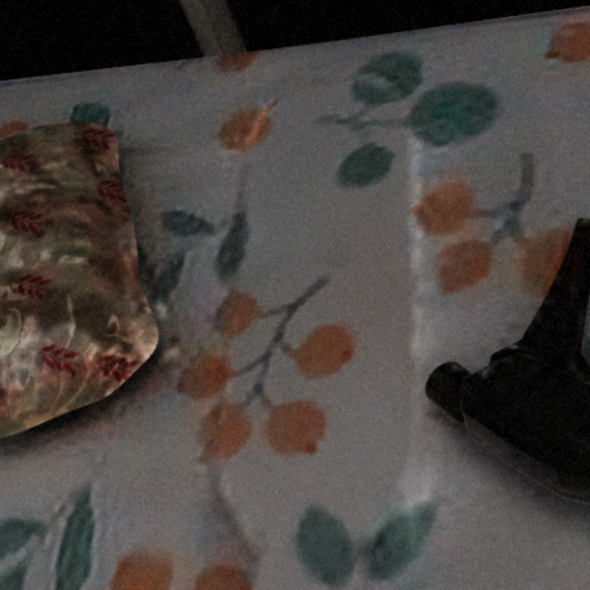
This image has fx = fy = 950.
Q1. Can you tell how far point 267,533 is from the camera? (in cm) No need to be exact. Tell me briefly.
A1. The camera is separated from point 267,533 by 30 centimeters.

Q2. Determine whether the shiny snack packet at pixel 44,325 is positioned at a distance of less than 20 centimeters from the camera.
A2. No.

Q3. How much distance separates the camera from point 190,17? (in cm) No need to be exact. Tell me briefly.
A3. The estimated depth of point 190,17 from the camera is 89 centimeters.

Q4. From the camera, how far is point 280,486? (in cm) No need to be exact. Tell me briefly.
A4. The camera is separated from point 280,486 by 31 centimeters.

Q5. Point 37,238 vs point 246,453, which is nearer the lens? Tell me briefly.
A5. Between point 246,453 and point 37,238, the nearer to the camera turns out to be point 246,453.

